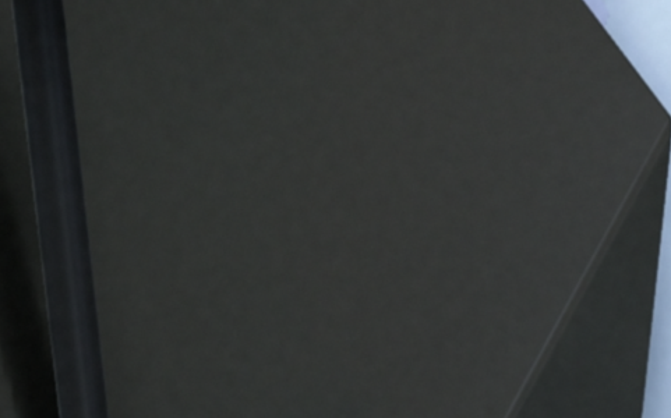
(1) What is the distance between the surface at (475, 277) and the surface at (276, 400), measured point to point in centimetres? Format: JSON
Solution: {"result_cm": 5.2}
(2) I'd like the distance from the camera to the surface at (195, 355). [centimetres] Format: JSON
Solution: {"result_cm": 51.3}
(3) Tell me the distance between the camera and the surface at (475, 277). [centimetres] Format: JSON
Solution: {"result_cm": 51.4}
(4) From the surface at (614, 75), how far is the surface at (620, 414) in centimetres? Format: JSON
Solution: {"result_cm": 7.9}
(5) Tell me if the surface at (428, 261) is beyond 21 centimeters from the camera. Format: JSON
Solution: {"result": true}
(6) quick q: the surface at (413, 305) under 26 centimeters from the cam? Format: JSON
Solution: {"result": false}
